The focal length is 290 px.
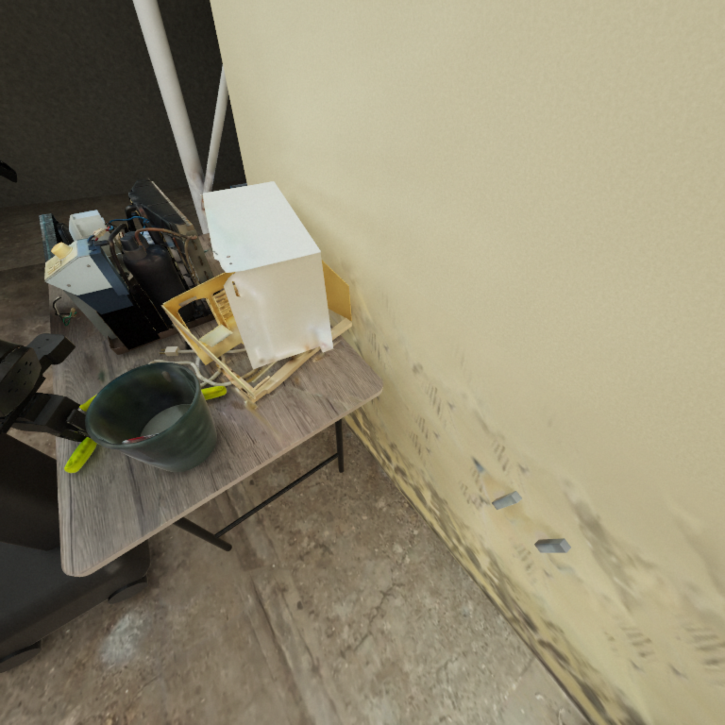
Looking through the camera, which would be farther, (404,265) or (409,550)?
(409,550)

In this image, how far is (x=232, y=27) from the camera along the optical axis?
0.783 m

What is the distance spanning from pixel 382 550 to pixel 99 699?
901mm

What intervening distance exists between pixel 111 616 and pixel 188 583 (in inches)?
8.81

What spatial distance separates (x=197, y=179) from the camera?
126.5 cm

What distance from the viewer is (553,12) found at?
310mm

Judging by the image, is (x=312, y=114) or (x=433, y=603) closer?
(x=312, y=114)

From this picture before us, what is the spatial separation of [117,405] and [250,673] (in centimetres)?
93.2

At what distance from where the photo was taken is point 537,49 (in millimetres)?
332

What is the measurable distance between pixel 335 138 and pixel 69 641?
1.621 m

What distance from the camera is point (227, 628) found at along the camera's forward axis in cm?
93.3

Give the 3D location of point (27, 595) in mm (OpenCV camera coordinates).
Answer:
(-883, 614, 763)

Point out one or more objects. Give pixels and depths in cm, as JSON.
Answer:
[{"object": "white metal casing", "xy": [246, 244], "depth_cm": 62.6}, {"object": "control panel box", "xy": [103, 286], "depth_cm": 62.7}, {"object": "white pole", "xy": [193, 173], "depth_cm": 124.4}, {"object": "dark green bucket", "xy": [182, 447], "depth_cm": 50.6}, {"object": "yellow-green screwdriver", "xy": [72, 467], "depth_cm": 54.7}]

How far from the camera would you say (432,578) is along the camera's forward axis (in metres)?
1.055

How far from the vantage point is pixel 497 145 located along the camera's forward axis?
0.405 meters

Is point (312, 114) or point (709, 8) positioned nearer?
point (709, 8)

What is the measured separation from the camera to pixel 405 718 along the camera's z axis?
830 mm

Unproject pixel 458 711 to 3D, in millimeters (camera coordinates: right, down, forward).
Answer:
(280, 1020, 846)
